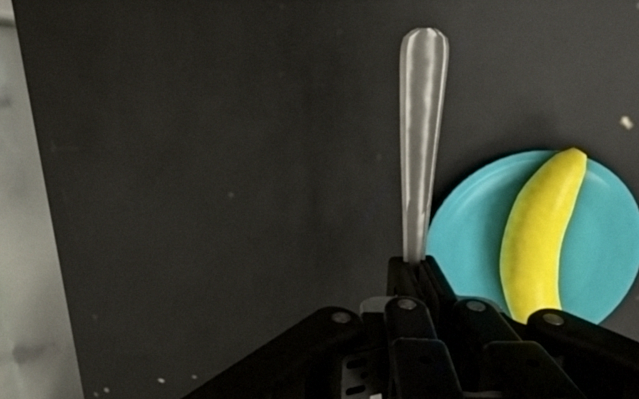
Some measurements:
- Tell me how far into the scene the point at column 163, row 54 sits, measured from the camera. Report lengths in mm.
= 194
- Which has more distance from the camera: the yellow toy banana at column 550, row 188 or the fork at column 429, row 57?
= yellow toy banana
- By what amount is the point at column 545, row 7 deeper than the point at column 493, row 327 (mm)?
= 73
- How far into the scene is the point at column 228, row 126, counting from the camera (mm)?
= 202
